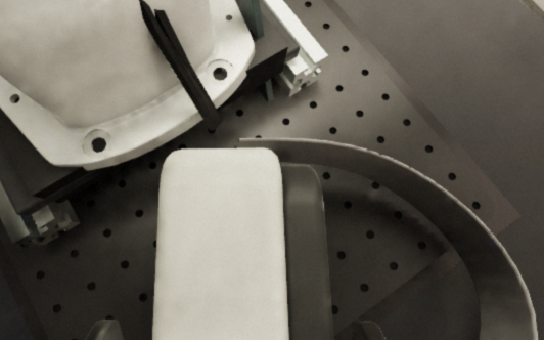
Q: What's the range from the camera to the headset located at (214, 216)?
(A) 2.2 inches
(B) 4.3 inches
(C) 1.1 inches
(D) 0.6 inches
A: B
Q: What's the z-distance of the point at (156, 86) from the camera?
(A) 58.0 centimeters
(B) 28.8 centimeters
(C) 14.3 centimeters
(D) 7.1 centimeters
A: C
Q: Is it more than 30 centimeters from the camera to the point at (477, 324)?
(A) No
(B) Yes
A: A
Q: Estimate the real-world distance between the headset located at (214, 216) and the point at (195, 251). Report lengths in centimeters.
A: 1.6 centimeters
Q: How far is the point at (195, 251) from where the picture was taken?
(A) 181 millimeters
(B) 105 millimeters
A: B
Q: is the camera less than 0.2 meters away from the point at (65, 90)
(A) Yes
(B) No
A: A
